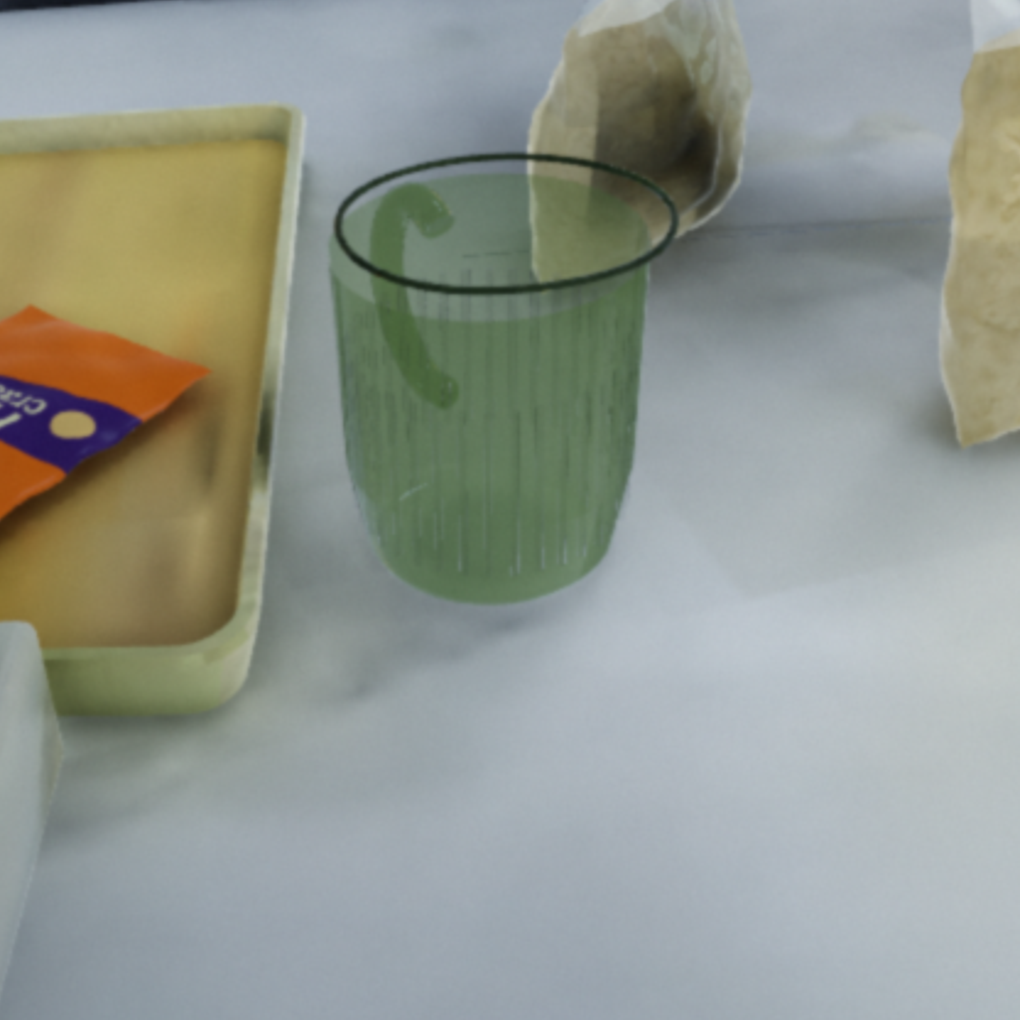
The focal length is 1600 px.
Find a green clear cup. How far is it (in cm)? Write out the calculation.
Position in the image: (530, 481)
Opposite edges: (336, 348), (639, 401)
Apparent size = sqrt((639 - 336)^2 + (401 - 348)^2) = 308 px
Real size: about 7.8 cm
Depth = focal length * real size / apparent size = 1600 * 7.8 / 308 = 40.5 cm
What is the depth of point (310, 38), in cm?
78.8
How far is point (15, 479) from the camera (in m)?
0.460
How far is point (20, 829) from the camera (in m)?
0.354
